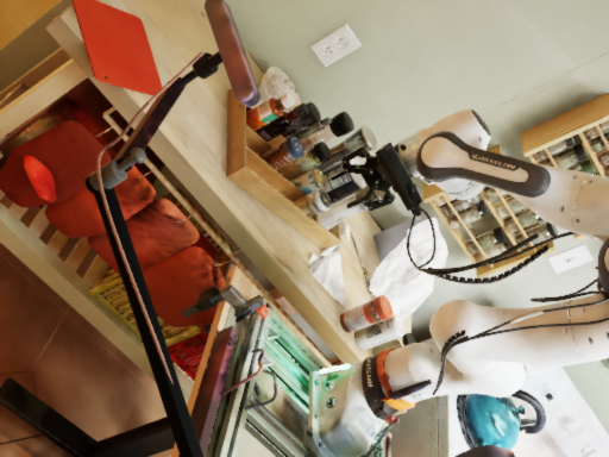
From the lens, the red mat near (131, 58) is about 4.5 feet away.
From the lens, the red lidded jar near (350, 323) is about 5.4 feet away.
From the lens, point (336, 50) is about 5.8 feet away.
